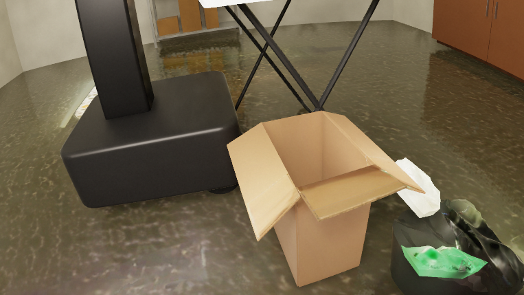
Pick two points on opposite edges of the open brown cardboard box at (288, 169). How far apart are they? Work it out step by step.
True size ≈ 42.5 cm
Opposite edges: (248, 130), (363, 241)
Apparent size = √((363 - 248)² + (241 - 130)²) = 160 px
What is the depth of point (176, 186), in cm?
102.1
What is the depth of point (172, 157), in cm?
96.8
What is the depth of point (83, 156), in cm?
90.3
